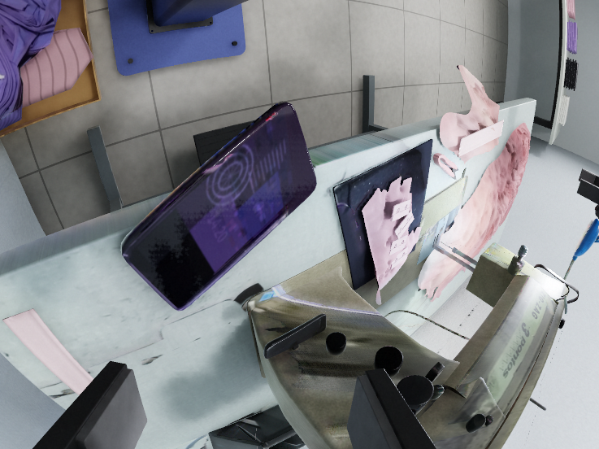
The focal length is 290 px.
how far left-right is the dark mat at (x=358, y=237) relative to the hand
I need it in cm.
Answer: Right: 10.9 cm
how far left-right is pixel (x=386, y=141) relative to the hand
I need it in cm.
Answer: Right: 13.5 cm
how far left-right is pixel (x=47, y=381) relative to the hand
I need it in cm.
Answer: Left: 19.9 cm
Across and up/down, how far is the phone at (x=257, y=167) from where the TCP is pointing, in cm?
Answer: Right: 0.1 cm, up: 8.2 cm
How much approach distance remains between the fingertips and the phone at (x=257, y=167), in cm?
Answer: Roughly 12.8 cm
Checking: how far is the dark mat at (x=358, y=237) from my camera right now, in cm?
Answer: Roughly 31.3 cm
